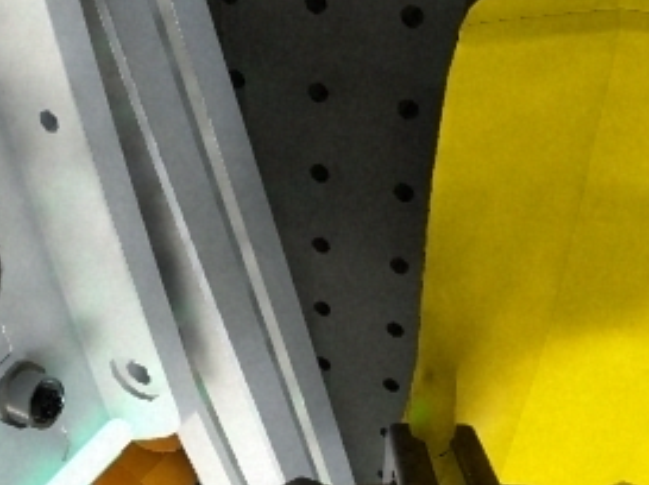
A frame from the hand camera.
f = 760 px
Camera distance of the point at [614, 193] in centimetres? Use a full sentence.
Answer: The point at [614, 193] has a depth from the camera of 17.1 cm.
Camera distance of the point at [227, 29] in centimetres? Use a full sentence.
Answer: The point at [227, 29] has a depth from the camera of 20.3 cm.
Camera distance of the point at [517, 383] in centimetres? Use a full sentence.
Answer: The point at [517, 383] has a depth from the camera of 20.1 cm.
Camera distance of the point at [514, 257] in centimetres? Use a full sentence.
Answer: The point at [514, 257] has a depth from the camera of 16.8 cm.
Camera distance of the point at [590, 238] in centimetres? Use a full sentence.
Answer: The point at [590, 238] has a depth from the camera of 17.8 cm.
